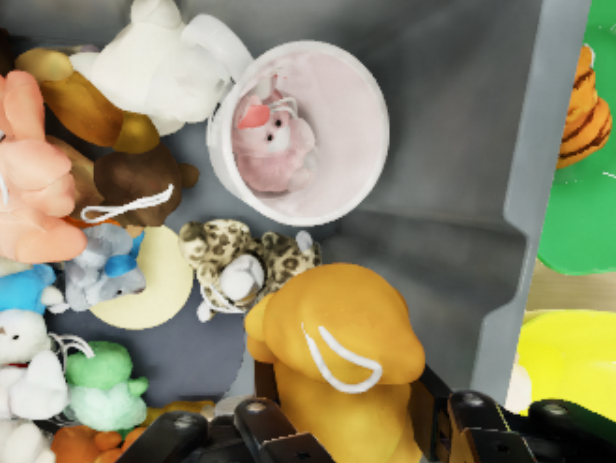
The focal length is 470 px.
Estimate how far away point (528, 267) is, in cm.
16.9
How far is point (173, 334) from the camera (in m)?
0.312
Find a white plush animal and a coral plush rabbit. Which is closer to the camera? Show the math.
White plush animal: at (12, 387), depth: about 26.9 cm
Coral plush rabbit: at (21, 222), depth: about 20.0 cm
Compare the depths: 20.0 < 26.9
Closer: coral plush rabbit
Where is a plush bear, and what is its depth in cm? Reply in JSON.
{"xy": [0, 312], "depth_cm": 25.9}
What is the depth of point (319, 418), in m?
0.135
